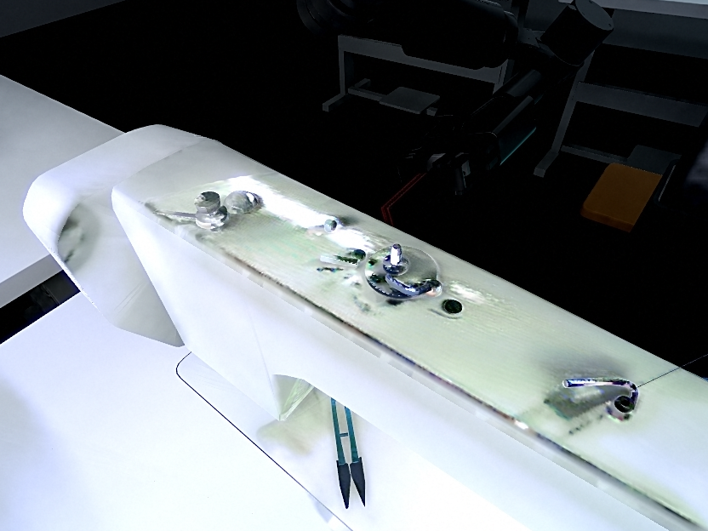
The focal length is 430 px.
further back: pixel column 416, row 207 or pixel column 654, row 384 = pixel column 416, row 207
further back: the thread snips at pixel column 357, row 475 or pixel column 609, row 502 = thread snips at pixel column 357, row 475
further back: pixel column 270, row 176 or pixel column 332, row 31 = pixel column 332, row 31
